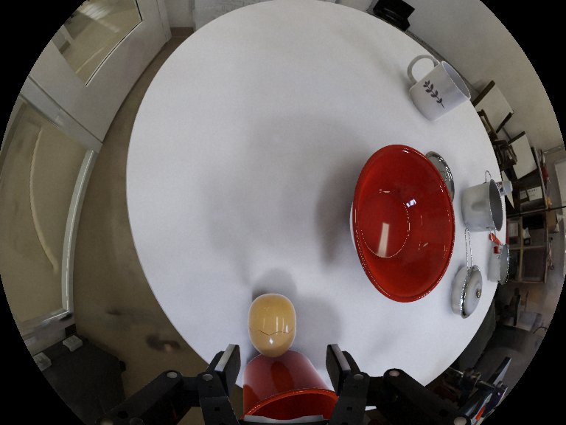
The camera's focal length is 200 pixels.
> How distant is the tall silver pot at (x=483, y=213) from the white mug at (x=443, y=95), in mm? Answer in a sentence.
The estimated distance from the tall silver pot at (x=483, y=213) to the white mug at (x=443, y=95) is 209 mm.
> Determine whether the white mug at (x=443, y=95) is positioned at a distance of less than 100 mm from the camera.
No
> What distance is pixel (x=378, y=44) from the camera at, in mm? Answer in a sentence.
The distance between the lens and pixel (x=378, y=44) is 293 mm.
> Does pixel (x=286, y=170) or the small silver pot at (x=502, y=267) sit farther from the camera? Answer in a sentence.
Of pixel (x=286, y=170) and the small silver pot at (x=502, y=267), the one farther from the camera is the small silver pot at (x=502, y=267).
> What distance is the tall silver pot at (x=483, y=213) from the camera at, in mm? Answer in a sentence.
From the viewpoint of this photo, the tall silver pot at (x=483, y=213) is 217 mm away.
